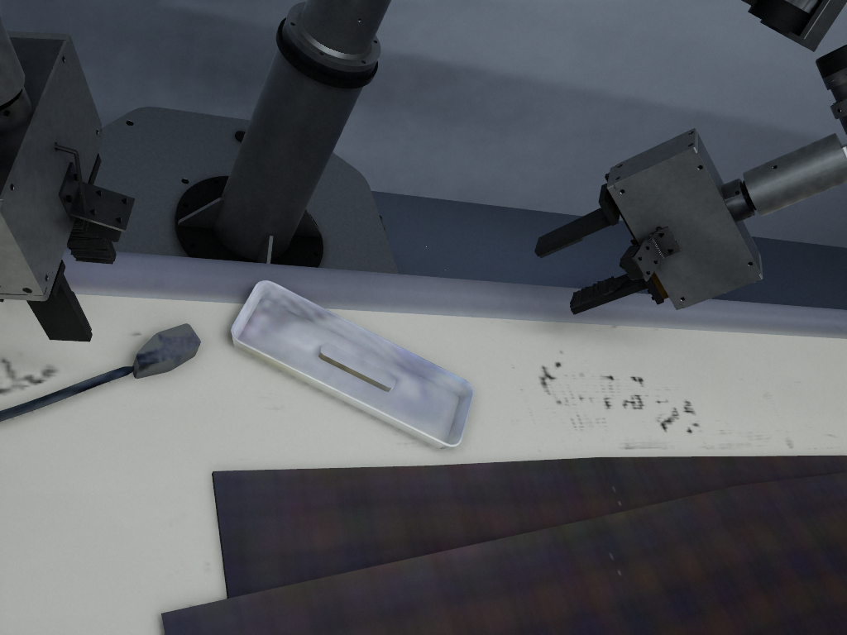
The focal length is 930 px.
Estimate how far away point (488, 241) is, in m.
2.337
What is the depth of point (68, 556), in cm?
64.5
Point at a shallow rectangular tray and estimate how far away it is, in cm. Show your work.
Location: (277, 333)
Opposite edges: (242, 308), (467, 421)
Apparent span = sqrt((467 - 242)^2 + (421 - 308)^2) = 252 px
Actual span: about 22.8 cm
Distance = focal length * actual span / apparent span = 930 * 22.8 / 252 = 84.1 cm
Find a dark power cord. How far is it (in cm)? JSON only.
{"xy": [156, 357], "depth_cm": 75.3}
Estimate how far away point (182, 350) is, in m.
0.768
